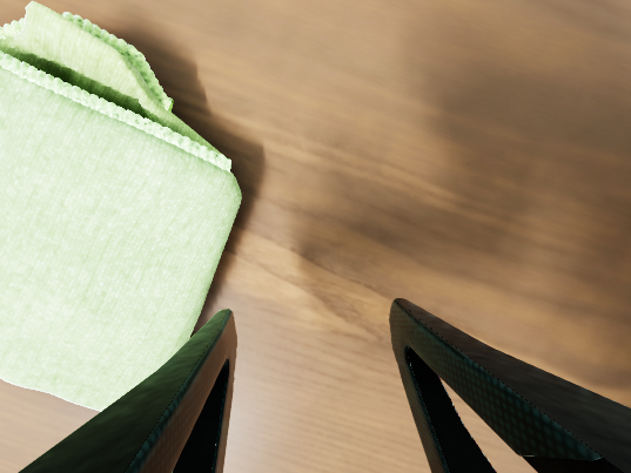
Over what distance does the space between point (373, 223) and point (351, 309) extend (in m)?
0.047

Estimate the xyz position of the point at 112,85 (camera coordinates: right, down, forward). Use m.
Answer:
(-0.089, -0.066, 0.113)

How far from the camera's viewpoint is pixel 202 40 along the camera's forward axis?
0.138m

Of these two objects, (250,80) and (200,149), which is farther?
(250,80)

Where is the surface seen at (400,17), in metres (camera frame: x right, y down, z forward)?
(0.043, -0.115, 0.147)

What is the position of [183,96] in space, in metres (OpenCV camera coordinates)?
(-0.069, -0.073, 0.138)

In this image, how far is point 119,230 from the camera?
0.348 feet

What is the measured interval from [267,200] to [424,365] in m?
0.100

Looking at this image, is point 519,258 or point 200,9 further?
point 519,258

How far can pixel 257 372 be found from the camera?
0.147m

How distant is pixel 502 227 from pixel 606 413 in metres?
0.130

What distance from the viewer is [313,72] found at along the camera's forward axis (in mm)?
144

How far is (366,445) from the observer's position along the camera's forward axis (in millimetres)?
154

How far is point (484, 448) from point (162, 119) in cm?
23.3

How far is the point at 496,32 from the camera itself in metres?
0.153

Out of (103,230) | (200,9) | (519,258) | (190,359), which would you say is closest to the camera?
(190,359)

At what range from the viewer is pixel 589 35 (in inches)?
6.21

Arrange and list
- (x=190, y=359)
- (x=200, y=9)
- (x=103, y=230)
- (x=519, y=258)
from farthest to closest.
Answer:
1. (x=519, y=258)
2. (x=200, y=9)
3. (x=103, y=230)
4. (x=190, y=359)

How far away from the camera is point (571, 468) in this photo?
4.0cm

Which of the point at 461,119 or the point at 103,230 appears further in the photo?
the point at 461,119

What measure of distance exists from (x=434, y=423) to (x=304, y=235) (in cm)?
9.4

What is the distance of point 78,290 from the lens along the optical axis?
0.105 meters

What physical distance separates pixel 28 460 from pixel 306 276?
0.578ft
